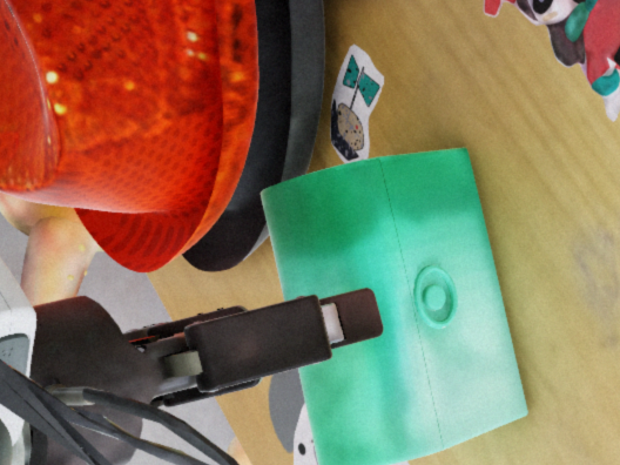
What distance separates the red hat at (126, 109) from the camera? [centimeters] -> 90.3 cm
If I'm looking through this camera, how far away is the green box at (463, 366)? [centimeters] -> 84.7 cm
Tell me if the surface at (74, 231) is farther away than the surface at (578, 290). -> Yes
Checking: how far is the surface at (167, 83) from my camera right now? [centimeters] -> 91.3 cm
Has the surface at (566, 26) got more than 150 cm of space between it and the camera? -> No
